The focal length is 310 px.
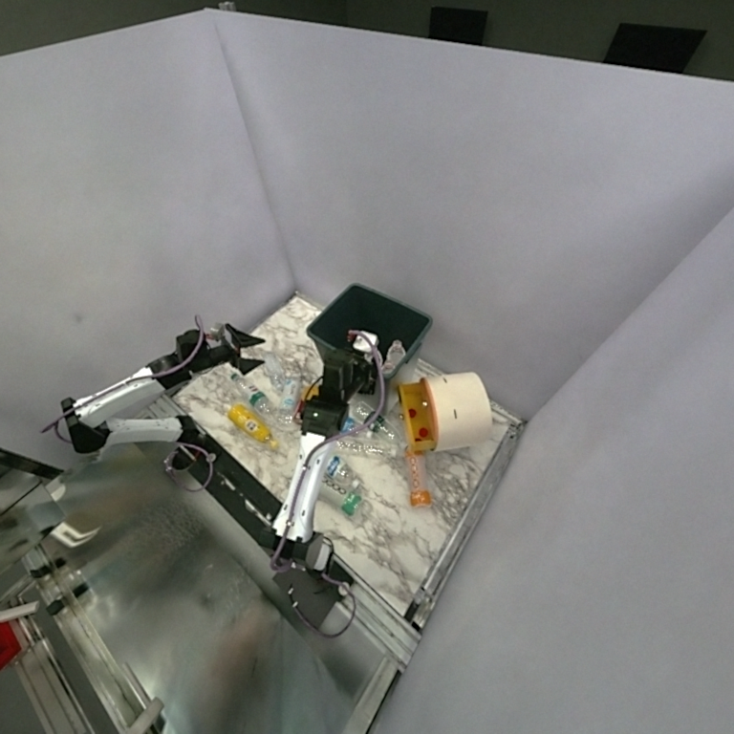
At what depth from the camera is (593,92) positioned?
479 millimetres

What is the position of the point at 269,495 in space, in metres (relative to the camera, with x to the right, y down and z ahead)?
(-0.318, 0.421, 1.019)

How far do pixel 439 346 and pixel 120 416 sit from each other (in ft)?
3.96

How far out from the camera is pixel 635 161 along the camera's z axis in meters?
0.50

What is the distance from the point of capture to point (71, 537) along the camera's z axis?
3.185ft

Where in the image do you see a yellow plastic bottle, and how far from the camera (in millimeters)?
[244,416], 1107 millimeters

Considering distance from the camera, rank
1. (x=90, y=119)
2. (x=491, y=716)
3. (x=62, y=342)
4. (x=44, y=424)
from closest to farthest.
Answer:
(x=491, y=716), (x=90, y=119), (x=62, y=342), (x=44, y=424)

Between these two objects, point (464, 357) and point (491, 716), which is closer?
point (491, 716)

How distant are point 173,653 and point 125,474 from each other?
56.4 centimetres

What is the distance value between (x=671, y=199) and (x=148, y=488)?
150.6 cm

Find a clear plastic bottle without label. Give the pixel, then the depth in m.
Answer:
(363, 446), 1.036 m

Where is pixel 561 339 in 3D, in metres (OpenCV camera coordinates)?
(0.508, -0.071, 0.812)

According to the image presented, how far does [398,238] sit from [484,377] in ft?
1.88

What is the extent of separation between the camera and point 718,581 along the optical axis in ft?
0.63

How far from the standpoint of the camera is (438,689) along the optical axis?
20.35 inches

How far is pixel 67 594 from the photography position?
0.90 metres

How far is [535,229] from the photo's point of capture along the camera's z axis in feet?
2.19

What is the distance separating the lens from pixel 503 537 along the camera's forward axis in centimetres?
65.8

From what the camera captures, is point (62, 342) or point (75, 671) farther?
point (75, 671)
